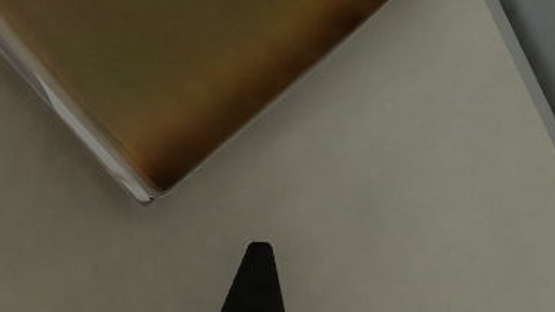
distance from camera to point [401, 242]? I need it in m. 0.195
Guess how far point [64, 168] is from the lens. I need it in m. 0.169
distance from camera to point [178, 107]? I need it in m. 0.095
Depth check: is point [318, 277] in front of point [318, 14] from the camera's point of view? nope
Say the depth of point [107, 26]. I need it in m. 0.093
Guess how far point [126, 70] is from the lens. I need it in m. 0.094
